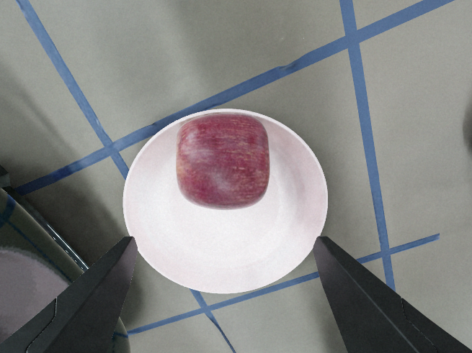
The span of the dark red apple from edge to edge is 6.3 centimeters.
